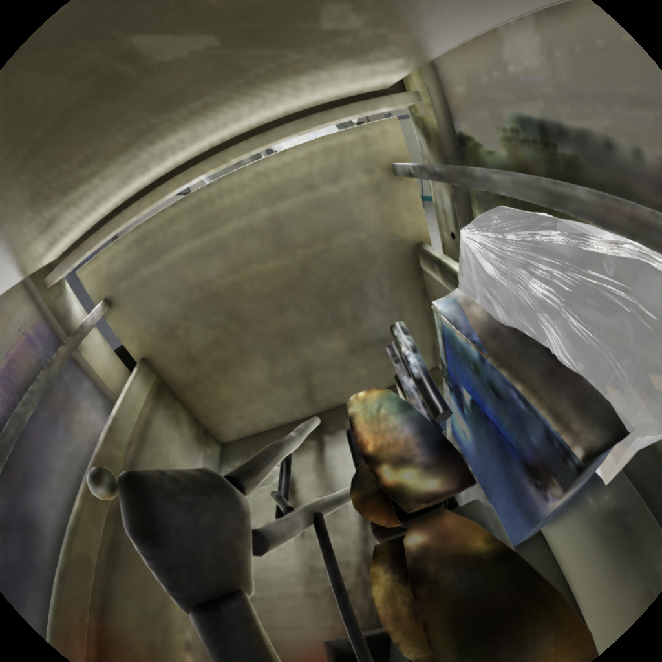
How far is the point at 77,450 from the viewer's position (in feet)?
0.547

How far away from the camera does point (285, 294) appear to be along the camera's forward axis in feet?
0.900

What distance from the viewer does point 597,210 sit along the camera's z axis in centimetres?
6.1

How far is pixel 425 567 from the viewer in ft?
0.306

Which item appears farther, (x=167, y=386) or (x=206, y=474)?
(x=167, y=386)

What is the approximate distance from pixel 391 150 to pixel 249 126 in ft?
0.414

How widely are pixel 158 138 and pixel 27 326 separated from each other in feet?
0.686

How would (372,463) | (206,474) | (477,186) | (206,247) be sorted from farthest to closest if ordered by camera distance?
(206,247) > (372,463) > (477,186) > (206,474)

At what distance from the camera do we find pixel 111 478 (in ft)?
0.161

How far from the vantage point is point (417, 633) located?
0.255 feet

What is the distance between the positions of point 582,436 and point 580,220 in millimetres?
99

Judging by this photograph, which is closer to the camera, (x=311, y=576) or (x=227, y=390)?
(x=311, y=576)

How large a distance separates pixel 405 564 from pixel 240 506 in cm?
10.2

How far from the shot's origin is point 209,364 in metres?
0.300

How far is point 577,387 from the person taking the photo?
90 mm

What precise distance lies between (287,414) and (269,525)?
0.269 meters

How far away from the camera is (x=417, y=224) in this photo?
0.847 ft

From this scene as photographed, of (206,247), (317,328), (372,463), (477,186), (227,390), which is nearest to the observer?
(477,186)

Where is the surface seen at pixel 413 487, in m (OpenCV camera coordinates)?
(0.042, 0.080, 0.130)

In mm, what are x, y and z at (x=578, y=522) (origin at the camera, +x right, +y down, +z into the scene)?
(156, 120, 106)

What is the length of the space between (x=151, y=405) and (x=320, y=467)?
197mm

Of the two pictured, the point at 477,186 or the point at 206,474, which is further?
the point at 477,186

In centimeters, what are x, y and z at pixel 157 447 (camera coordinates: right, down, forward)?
(-17.8, 11.9, 24.4)
